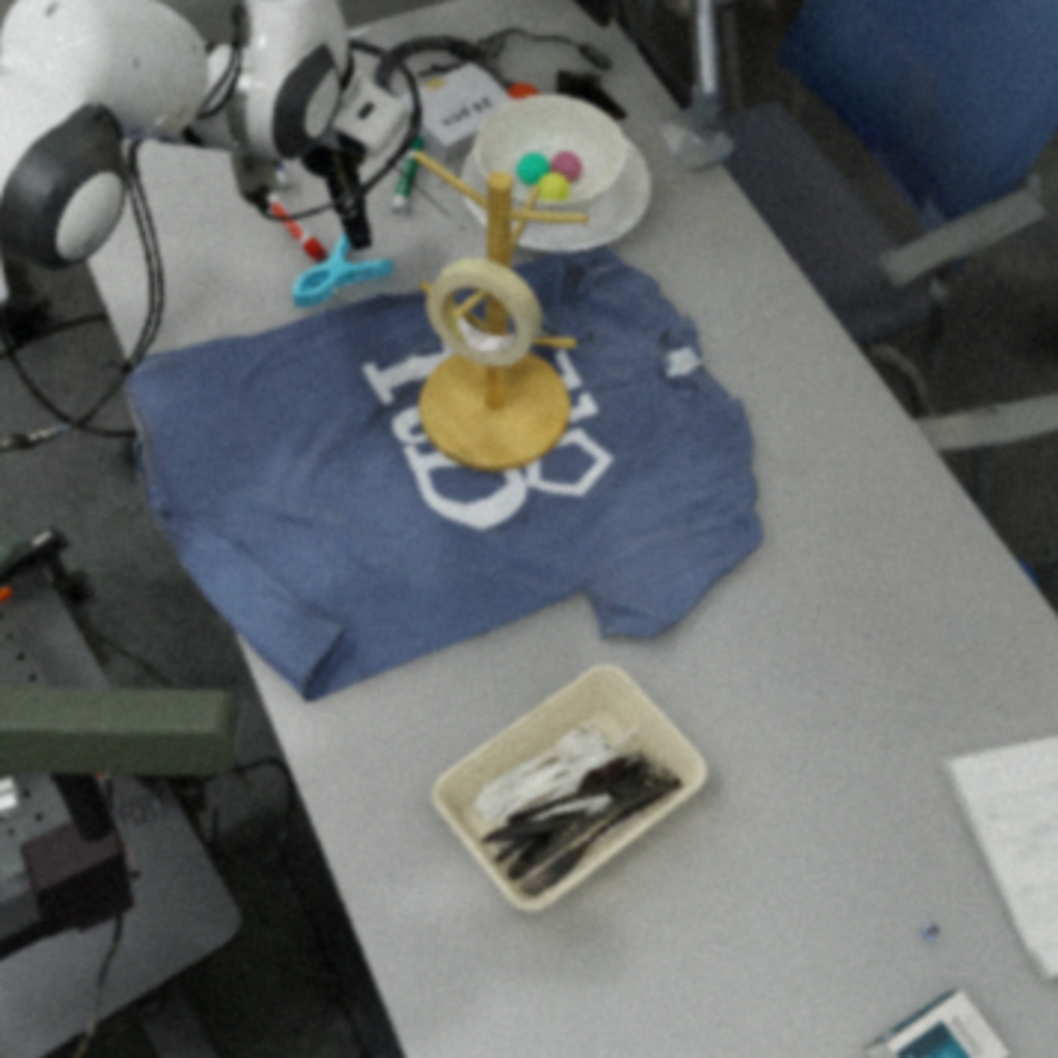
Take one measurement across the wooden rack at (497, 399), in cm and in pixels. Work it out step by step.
Actual size ≈ 16.4 cm
Opposite edges: (419, 413), (570, 413)
Apparent size = 570 - 419 = 151 px
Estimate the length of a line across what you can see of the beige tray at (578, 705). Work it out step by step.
Actual size ≈ 22.0 cm
Opposite edges: (475, 855), (662, 710)
Apparent size = √((662 - 475)² + (855 - 710)²) = 237 px
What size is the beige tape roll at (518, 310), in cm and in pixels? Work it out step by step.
Actual size ≈ 11.3 cm
Opposite edges: (443, 270), (525, 353)
Apparent size = √((525 - 443)² + (353 - 270)²) = 117 px
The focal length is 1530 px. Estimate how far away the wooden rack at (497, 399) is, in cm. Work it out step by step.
Depth = focal length · actual size / apparent size = 1530 · 16.4 / 151 = 166.2 cm
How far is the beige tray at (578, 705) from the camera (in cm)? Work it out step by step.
Depth = focal length · actual size / apparent size = 1530 · 22.0 / 237 = 142.0 cm
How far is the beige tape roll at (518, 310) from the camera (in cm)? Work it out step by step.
Depth = focal length · actual size / apparent size = 1530 · 11.3 / 117 = 147.8 cm
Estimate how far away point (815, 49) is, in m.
2.27
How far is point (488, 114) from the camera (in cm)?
188.3
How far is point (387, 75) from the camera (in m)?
1.95
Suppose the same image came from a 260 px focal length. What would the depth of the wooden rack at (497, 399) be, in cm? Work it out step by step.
Depth = focal length · actual size / apparent size = 260 · 16.4 / 151 = 28.2 cm
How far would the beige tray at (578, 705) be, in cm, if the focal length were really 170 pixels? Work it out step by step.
Depth = focal length · actual size / apparent size = 170 · 22.0 / 237 = 15.8 cm
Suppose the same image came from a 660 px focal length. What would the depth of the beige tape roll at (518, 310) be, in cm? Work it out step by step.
Depth = focal length · actual size / apparent size = 660 · 11.3 / 117 = 63.7 cm
